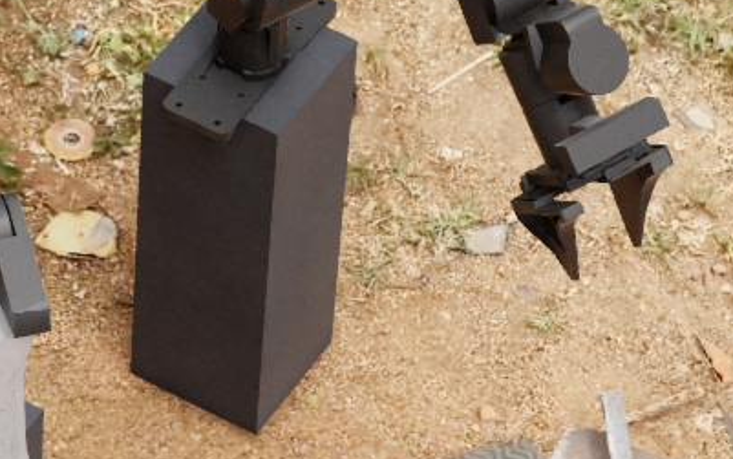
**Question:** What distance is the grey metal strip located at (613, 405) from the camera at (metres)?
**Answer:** Its depth is about 4.33 m.

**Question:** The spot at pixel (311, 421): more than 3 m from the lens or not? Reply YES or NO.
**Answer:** YES

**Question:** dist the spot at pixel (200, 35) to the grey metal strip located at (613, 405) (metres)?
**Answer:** Looks like 0.58 m.

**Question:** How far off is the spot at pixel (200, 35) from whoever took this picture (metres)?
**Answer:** It's about 4.65 m away.

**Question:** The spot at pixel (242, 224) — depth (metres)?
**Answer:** 4.68 m or so.

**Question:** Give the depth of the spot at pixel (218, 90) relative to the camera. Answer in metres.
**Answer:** It's 4.60 m away.

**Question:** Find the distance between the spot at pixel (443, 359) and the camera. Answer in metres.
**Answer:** It's 4.96 m away.

